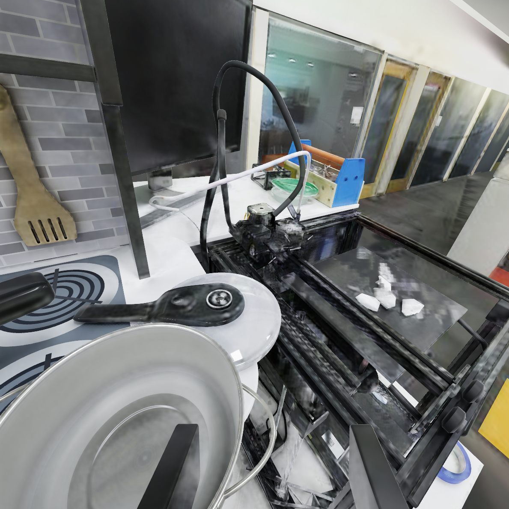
Operator: can u tell if the wooden spatula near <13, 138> is left or right of gripper
[a] right
[b] left
Robot: [b] left
Operator: What forward distance along the approach axis separates the fingertips from the wooden spatula?
[a] 0.311m
[b] 0.156m
[c] 0.621m
[d] 1.240m
Robot: [b] 0.156m
Operator: How far must the fingertips go to be at point <409, 503>?
[a] 0.198m
[b] 0.403m
Robot: [a] 0.198m
Operator: What's the straight-line gap from fingertip to point <230, 265>?
[a] 0.327m
[b] 0.460m
[c] 0.646m
Robot: [a] 0.327m
